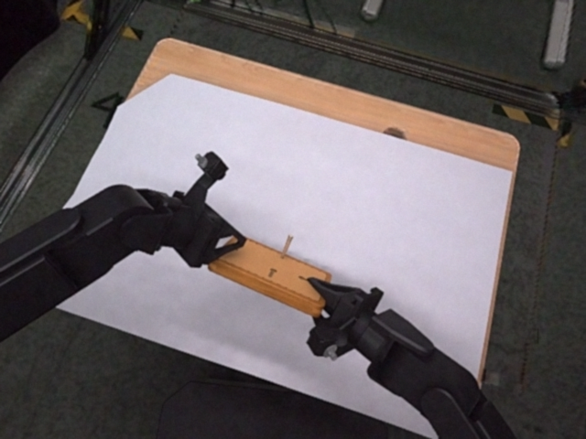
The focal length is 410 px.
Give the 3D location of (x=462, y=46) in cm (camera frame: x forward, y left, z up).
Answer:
(181.3, -74.8, 76.4)

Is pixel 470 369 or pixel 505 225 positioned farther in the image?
pixel 505 225

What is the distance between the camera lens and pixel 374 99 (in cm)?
87.5

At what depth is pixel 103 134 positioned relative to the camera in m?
1.630

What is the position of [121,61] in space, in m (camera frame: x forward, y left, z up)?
(1.745, 0.728, 0.670)

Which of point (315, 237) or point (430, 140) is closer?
point (315, 237)

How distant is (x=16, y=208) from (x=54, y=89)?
0.530 m

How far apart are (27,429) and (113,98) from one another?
1.225 meters

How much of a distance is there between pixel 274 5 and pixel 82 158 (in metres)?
1.068

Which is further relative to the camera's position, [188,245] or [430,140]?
[430,140]

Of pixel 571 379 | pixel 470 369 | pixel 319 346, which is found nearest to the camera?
pixel 319 346

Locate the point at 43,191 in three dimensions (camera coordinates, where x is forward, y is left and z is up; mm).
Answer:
(1546, 938, 105)

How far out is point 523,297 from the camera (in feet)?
4.776

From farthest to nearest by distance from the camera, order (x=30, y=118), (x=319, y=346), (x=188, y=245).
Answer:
(x=30, y=118)
(x=188, y=245)
(x=319, y=346)

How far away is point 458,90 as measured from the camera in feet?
5.697

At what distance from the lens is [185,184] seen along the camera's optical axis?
778 mm

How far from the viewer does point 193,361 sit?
1362 millimetres

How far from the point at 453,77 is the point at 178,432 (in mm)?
1631

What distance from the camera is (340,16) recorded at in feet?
6.073

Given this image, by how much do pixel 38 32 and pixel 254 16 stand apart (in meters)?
0.911

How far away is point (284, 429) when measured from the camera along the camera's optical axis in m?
1.088

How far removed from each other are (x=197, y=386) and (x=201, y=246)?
0.754m

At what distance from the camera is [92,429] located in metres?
1.290
